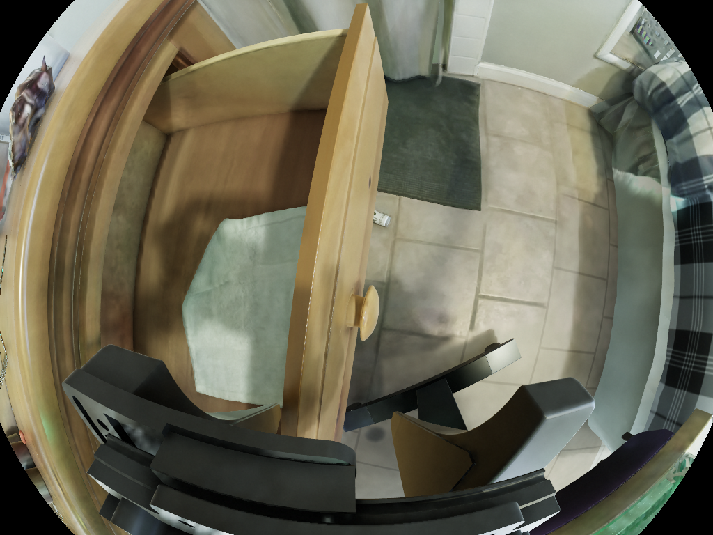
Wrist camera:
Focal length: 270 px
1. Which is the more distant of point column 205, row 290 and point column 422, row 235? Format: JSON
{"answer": "point column 422, row 235"}
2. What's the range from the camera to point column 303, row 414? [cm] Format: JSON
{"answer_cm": 14.7}
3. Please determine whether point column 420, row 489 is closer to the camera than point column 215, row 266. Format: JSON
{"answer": true}
